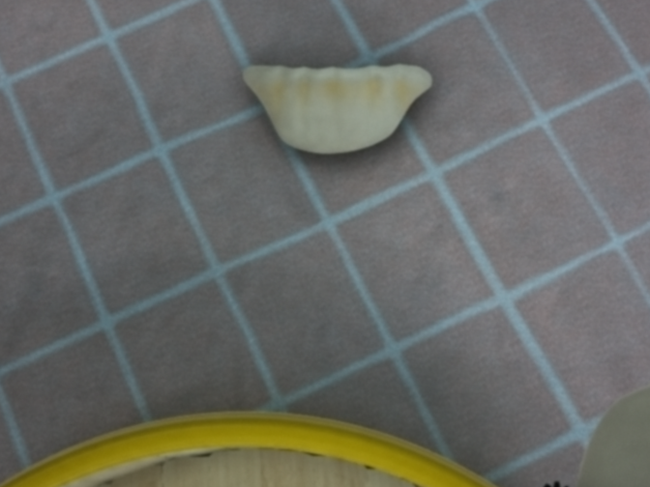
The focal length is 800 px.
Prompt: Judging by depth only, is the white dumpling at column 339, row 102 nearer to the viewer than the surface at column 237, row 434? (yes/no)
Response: no

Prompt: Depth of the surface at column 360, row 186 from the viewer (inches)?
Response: 10.4 inches

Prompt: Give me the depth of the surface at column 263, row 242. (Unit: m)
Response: 0.259 metres

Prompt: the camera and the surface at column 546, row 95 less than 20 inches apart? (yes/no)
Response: yes

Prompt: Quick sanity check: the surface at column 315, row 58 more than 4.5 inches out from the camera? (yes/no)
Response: yes

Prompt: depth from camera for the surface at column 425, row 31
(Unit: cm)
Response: 27.9 centimetres

